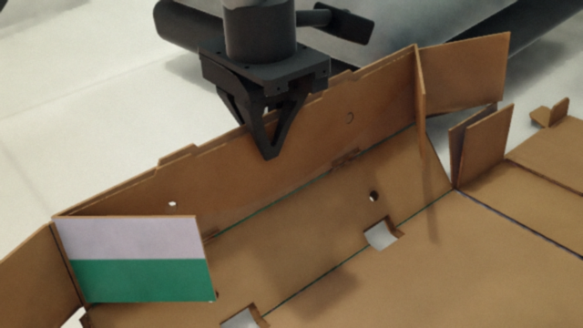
In camera coordinates, the flattened cardboard box at (317,132) has a depth of 22.7 inches.
The vector from the point at (16,262) to the flattened cardboard box at (317,132) has a length of 11.0 inches.
The direct distance between the point at (500,257) and the point at (484,189) works out to 4.2 inches.
The distance between the lens and the point at (484,189) is 26.6 inches.
Along the camera's viewing axis, the point at (561,327) is 20.3 inches out.
From where the picture was taken, the point at (335,101) is about 22.7 inches away.
